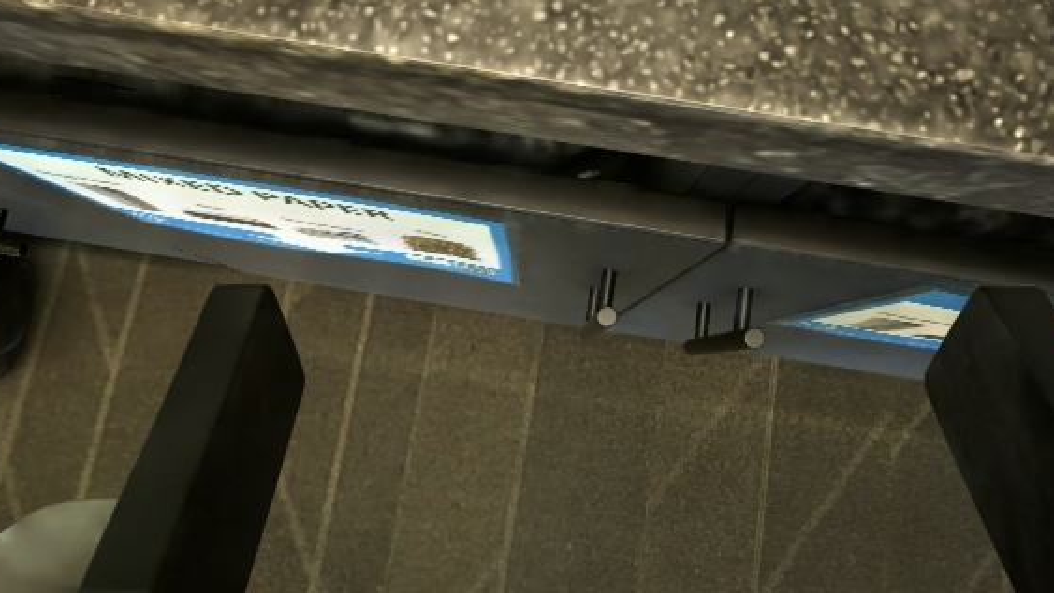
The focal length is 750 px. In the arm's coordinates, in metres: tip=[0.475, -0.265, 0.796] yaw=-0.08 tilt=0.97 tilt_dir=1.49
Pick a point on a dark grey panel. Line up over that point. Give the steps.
Dark grey panel: at (163, 197)
Where the gripper would land: (539, 362)
Gap right in the image ≈ -0.222 m
Gap up in the image ≈ 0.082 m
Image right, in the arm's axes = (cos(yaw), sin(yaw)) = (cos(-0.08), sin(-0.08)) = (0.997, -0.080)
Image up, in the arm's axes = (-sin(yaw), cos(yaw)) = (0.080, 0.997)
Move = gap right * image right + gap up * image up = -0.222 * (0.997, -0.080) + 0.082 * (0.080, 0.997) = (-0.215, 0.100) m
Target = tip + move = (0.475, -0.265) + (-0.215, 0.100) = (0.260, -0.165) m
Length of the move = sqrt((-0.215)^2 + 0.100^2) = 0.237 m
Lined up already (within 0.02 m)? 0.237 >= 0.02, so no
